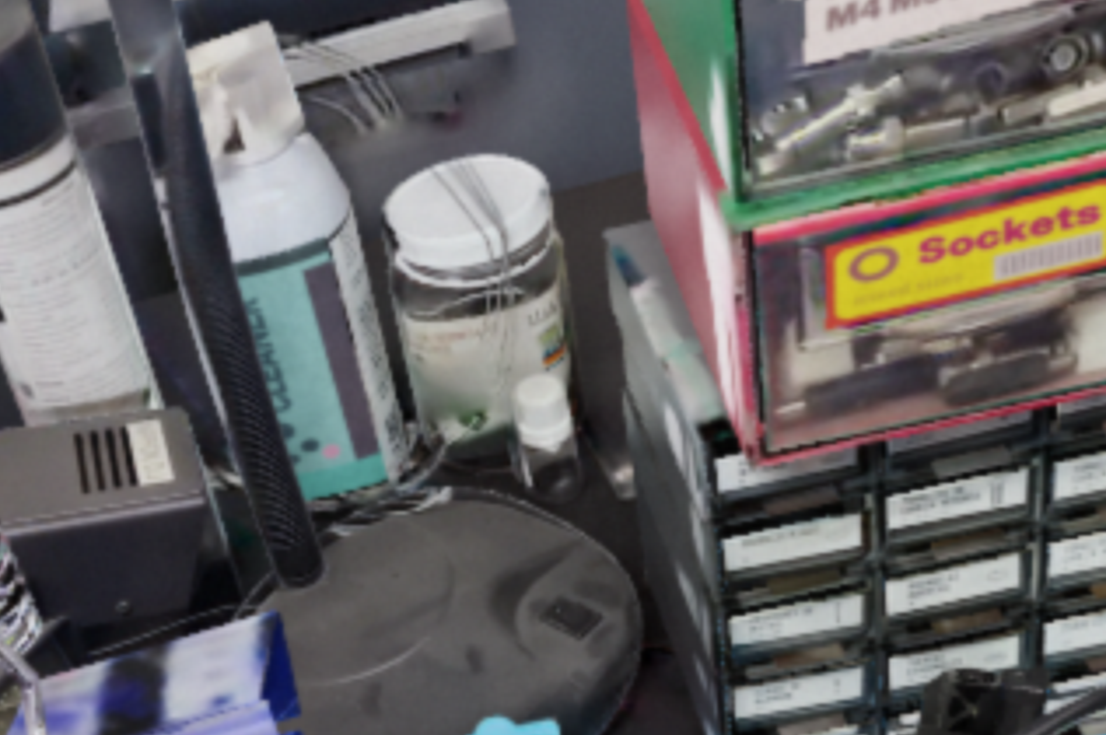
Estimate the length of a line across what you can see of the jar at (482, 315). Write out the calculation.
True size ≈ 13.4 cm
Endpoints: (459, 157), (506, 468)
Apparent size = √((506 − 459)² + (468 − 157)²) = 315 px
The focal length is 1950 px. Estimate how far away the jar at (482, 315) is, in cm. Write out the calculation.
Depth = focal length × true size ÷ apparent size = 1950 × 13.4 ÷ 315 = 83.0 cm
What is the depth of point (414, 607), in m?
0.76
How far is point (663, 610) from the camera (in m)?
0.75
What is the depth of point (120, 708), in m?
0.51
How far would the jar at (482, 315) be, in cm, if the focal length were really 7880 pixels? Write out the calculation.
Depth = focal length × true size ÷ apparent size = 7880 × 13.4 ÷ 315 = 335.2 cm
